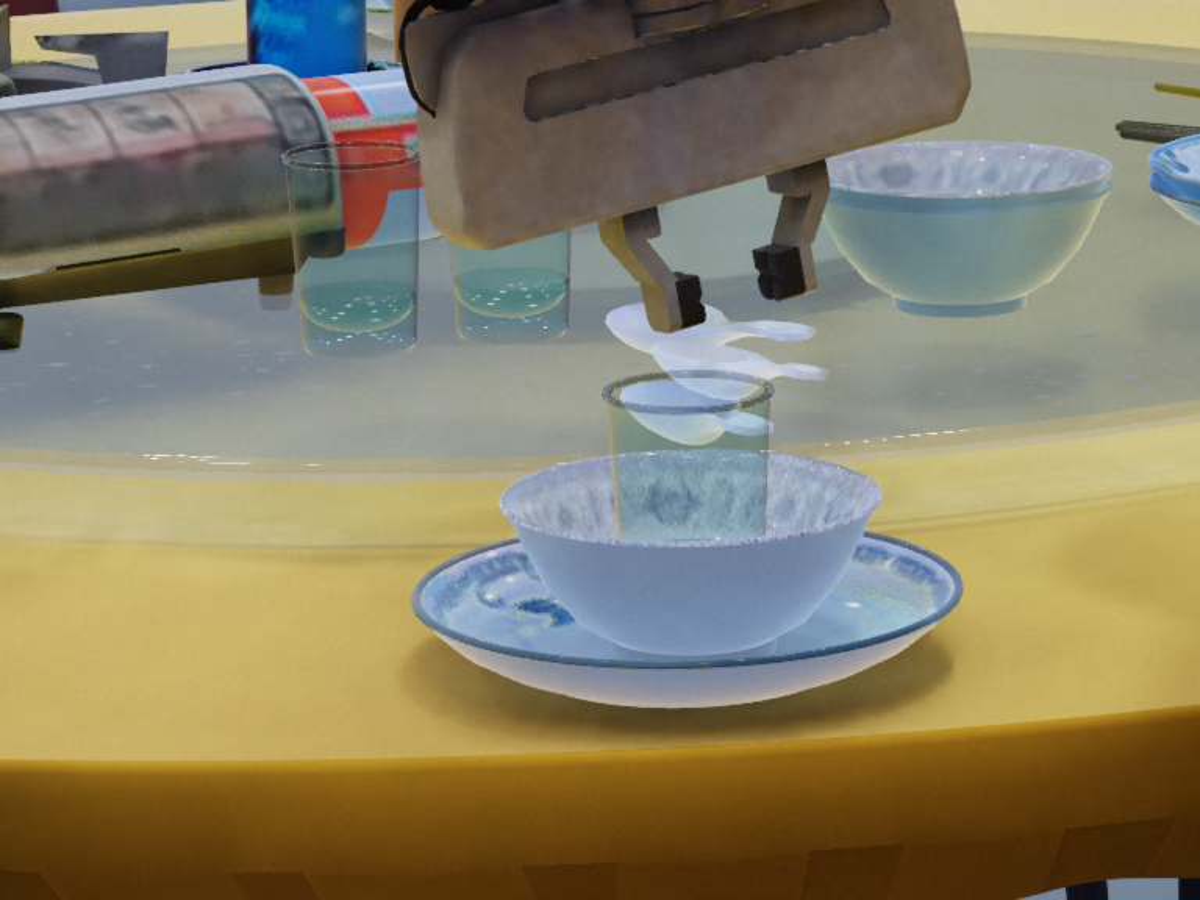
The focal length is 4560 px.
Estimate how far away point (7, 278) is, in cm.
166.0
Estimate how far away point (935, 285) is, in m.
1.687
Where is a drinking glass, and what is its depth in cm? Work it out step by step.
Position in the image: (366, 213)
Opposite edges: (293, 250), (418, 250)
Apparent size = 418 − 293 = 125 px
Physical size ≈ 4.5 cm
Distance from the camera = focal length × physical size ÷ apparent size = 4560 × 4.5 ÷ 125 = 164.2 cm
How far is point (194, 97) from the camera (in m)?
1.723
